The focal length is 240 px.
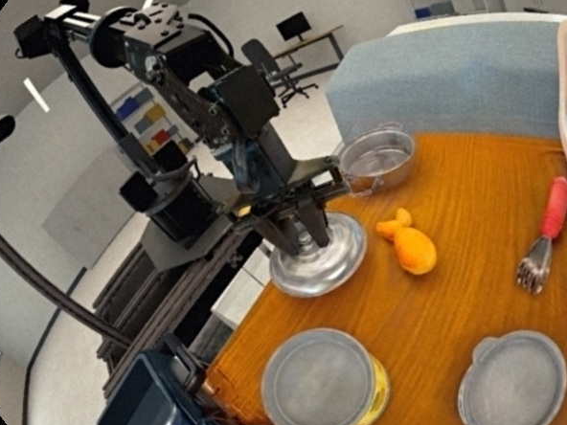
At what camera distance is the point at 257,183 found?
14.3 centimetres

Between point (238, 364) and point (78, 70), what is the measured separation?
0.401 meters

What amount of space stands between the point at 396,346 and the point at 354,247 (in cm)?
8.4

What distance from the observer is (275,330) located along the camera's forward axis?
205 millimetres

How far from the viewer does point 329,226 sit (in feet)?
0.702

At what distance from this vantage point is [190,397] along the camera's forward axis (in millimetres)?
152

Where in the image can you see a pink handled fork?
[555, 212]

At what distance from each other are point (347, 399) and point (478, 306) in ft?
0.375

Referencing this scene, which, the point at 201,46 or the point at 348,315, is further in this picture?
the point at 348,315

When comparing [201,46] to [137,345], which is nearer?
[201,46]

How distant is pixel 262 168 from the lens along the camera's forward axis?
15.4cm

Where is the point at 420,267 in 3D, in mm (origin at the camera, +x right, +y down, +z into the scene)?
(100, 40, 155)

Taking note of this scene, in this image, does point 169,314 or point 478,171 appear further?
point 169,314

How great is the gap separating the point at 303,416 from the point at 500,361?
116 mm

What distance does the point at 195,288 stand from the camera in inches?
12.16

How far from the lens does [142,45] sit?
0.096m

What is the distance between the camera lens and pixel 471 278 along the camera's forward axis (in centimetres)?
14.3

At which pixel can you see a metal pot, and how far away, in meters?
(385, 147), 0.304 meters

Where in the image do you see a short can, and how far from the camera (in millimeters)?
(496,376), 75 millimeters

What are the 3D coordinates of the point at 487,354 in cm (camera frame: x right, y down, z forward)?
(11.0, 7.8, 8.4)
